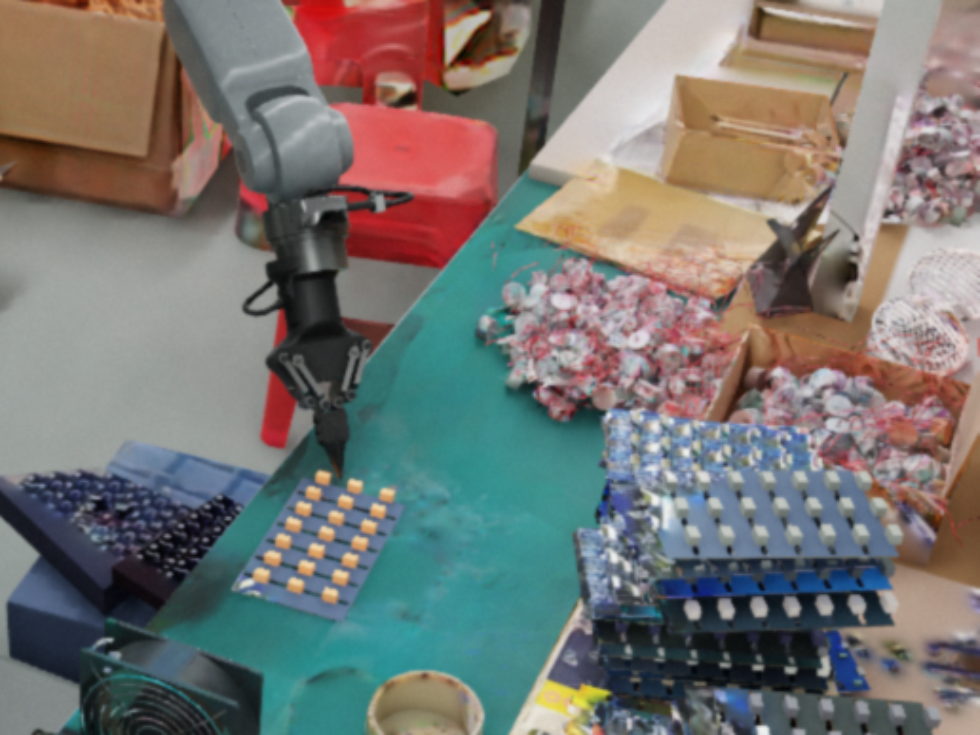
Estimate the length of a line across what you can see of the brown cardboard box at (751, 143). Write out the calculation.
True span ≈ 21.0 cm
Opposite edges: (664, 132), (841, 156)
Apparent span = √((841 − 664)² + (156 − 132)²) = 179 px
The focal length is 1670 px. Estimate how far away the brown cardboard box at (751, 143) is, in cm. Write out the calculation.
Distance from the camera = focal length × true span ÷ apparent span = 1670 × 21.0 ÷ 179 = 195.9 cm
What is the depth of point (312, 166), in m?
1.43
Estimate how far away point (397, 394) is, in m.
1.62
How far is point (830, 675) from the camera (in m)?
1.24
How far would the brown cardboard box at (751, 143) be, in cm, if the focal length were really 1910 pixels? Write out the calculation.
Distance from the camera = focal length × true span ÷ apparent span = 1910 × 21.0 ÷ 179 = 224.1 cm
